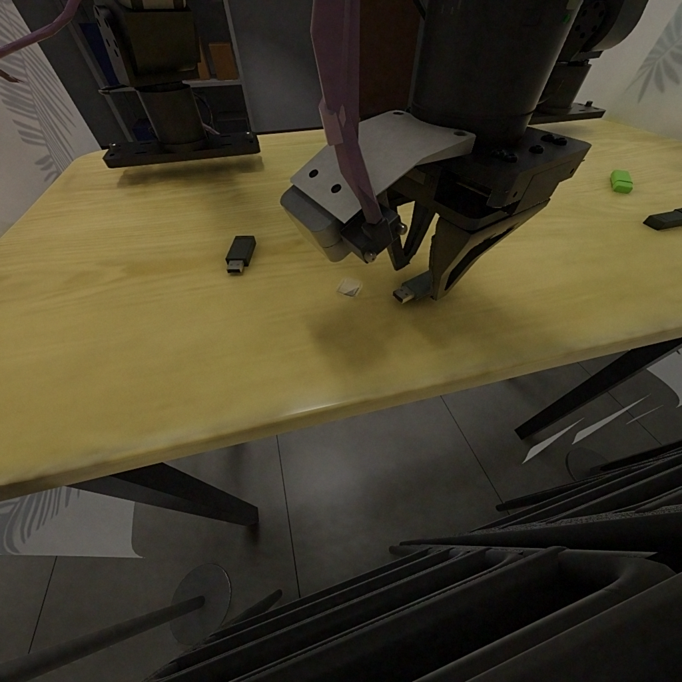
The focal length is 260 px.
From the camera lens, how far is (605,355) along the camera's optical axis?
1.075 metres

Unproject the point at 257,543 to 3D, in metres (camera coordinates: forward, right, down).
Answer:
(0.707, -0.225, 0.543)

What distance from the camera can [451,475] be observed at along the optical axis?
31.74 inches

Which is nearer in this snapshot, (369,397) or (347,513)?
(369,397)

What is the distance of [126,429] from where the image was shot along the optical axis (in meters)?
0.152

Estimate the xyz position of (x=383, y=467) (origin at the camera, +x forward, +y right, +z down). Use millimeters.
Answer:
(820, 134, 396)

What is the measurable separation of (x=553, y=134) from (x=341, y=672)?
0.263 m

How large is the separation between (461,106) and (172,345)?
215 millimetres

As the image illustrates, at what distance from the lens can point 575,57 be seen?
40.3cm

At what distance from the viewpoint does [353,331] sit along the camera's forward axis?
0.645ft

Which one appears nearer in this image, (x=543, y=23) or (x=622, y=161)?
(x=543, y=23)

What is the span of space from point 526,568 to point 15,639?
43.99 inches

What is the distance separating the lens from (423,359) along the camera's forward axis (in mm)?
180

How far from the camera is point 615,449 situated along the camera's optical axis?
2.789 ft

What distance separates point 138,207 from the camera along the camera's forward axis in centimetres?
32.1

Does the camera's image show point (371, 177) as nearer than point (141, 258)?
Yes

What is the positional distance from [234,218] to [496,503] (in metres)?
0.954
